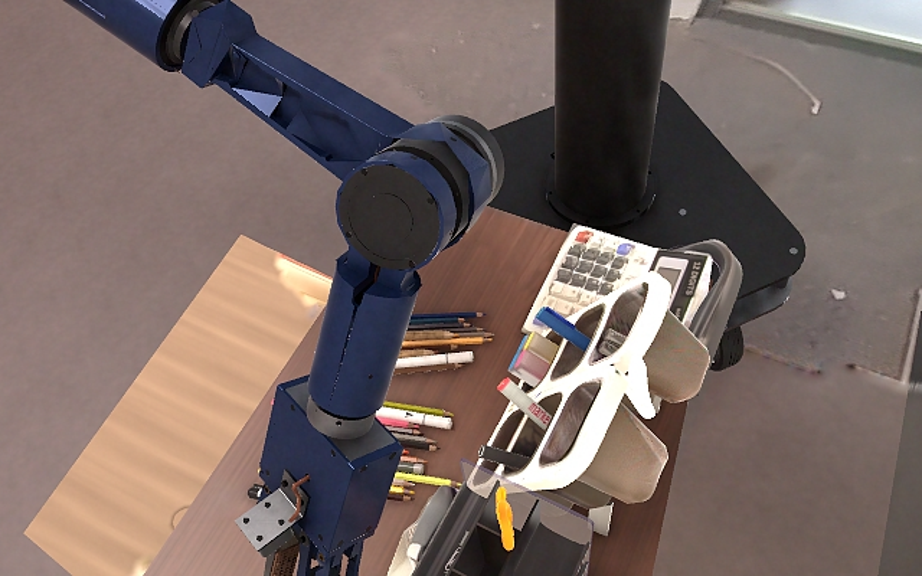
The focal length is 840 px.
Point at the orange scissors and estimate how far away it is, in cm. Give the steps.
Location: (500, 494)
Endpoints: (500, 487), (508, 549)
Span in pixels = sqrt((508 - 500)**2 + (549 - 487)**2) = 63 px
True span ~ 5.1 cm
Depth = focal length * true span / span in pixels = 840 * 5.1 / 63 = 68.0 cm
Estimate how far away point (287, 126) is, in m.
0.484
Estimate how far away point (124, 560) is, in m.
1.107
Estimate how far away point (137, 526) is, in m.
1.134
